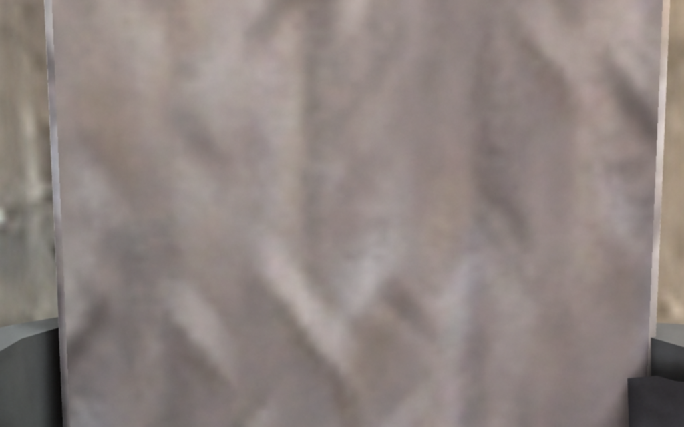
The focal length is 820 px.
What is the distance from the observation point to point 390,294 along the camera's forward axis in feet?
0.308

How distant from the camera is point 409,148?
0.302ft

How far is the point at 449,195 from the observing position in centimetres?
9.3

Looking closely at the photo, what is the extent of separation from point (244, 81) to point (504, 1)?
0.098 ft

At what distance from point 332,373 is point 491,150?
0.103 ft

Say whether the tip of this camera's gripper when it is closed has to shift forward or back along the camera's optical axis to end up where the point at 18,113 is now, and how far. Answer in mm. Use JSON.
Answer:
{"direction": "forward", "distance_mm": 34}

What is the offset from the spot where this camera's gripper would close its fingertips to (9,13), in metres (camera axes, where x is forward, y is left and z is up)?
(0.032, 0.059, 0.056)

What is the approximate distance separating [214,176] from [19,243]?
0.070 m

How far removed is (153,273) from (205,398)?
0.052 ft

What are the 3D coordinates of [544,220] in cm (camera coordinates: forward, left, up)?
(9.3, -2.3, -0.1)

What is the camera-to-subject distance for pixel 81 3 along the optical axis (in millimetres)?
90

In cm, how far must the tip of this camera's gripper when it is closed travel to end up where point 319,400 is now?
1.5

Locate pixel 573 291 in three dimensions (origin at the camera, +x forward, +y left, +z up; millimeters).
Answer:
(94, -26, -9)

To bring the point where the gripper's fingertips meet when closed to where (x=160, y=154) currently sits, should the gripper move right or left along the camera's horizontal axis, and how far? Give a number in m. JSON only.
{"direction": "left", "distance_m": 0.022}

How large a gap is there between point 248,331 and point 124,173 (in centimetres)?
2.3

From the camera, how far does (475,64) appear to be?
0.091 metres

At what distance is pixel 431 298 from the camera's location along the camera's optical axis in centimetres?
9.4

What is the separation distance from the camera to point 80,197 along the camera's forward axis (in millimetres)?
93

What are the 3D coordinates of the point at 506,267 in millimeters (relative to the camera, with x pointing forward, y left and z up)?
(94, -19, -6)

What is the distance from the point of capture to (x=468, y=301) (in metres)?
0.094

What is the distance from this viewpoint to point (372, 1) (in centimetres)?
9.0
